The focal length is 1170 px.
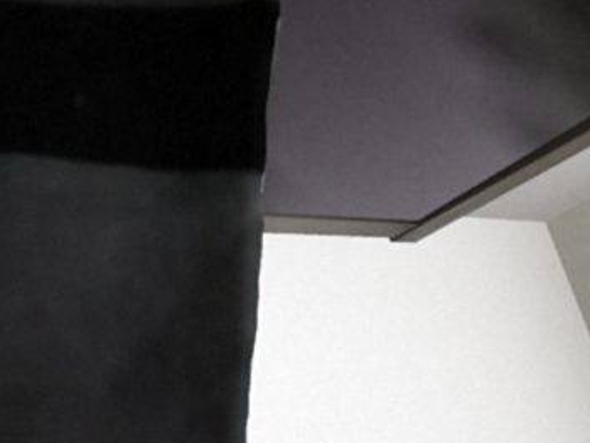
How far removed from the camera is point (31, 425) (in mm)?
232

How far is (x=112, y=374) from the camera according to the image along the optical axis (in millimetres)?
230

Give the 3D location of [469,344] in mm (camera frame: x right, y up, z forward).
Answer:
(307, -218, 2142)

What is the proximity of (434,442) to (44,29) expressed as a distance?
178.5 centimetres

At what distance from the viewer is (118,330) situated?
23.1 centimetres

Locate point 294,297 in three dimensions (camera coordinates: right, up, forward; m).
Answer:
(-0.002, -0.120, 1.881)

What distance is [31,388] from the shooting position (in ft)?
0.766

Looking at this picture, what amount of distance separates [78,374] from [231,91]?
6.4cm

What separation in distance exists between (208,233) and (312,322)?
166.8 centimetres

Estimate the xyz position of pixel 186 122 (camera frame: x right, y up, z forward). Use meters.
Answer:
(-0.021, 0.020, 0.230)

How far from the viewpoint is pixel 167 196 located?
229mm

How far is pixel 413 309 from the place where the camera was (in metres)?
2.078

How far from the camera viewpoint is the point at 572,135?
1.870 m

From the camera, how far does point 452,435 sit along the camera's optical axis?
199.9cm

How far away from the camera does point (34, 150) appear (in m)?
0.235
